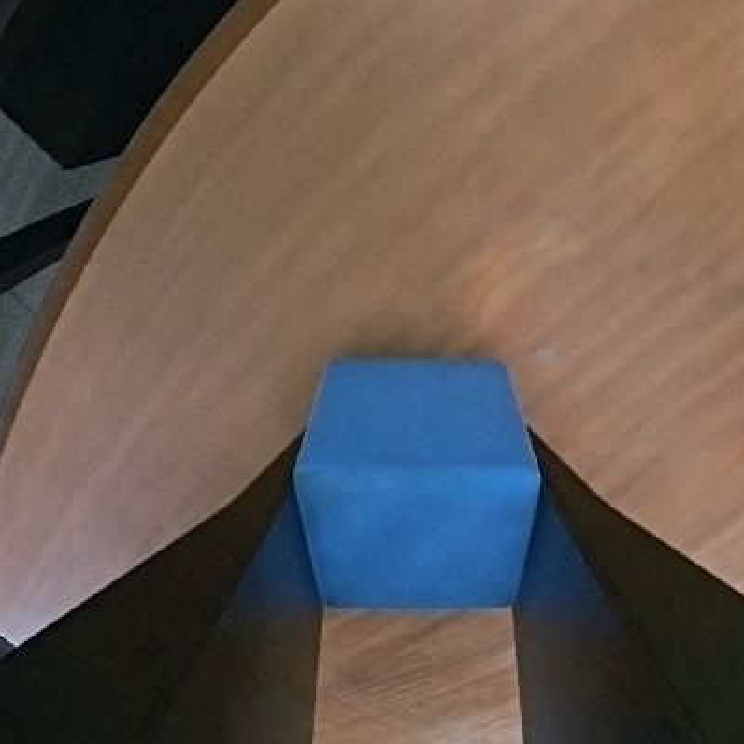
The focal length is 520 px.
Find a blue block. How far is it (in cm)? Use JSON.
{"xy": [382, 477], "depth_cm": 6.1}
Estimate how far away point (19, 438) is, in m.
0.098
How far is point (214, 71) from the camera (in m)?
0.064
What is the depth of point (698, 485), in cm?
10.3
